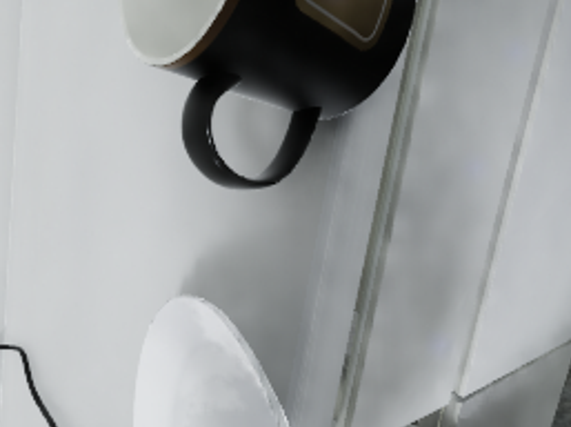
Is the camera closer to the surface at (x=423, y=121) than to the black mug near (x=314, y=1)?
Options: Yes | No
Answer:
No
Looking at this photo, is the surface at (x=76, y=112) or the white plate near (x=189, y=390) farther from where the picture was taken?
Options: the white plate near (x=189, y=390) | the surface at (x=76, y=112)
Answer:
the surface at (x=76, y=112)
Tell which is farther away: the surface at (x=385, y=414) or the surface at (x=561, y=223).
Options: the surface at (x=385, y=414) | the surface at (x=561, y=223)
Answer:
the surface at (x=561, y=223)
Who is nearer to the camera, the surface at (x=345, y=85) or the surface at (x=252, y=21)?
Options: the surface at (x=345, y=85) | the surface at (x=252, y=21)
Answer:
the surface at (x=252, y=21)
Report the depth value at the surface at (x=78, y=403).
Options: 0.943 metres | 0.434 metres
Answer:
0.434 metres
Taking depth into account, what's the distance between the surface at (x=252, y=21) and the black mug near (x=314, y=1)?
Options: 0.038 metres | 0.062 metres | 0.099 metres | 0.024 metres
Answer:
0.024 metres
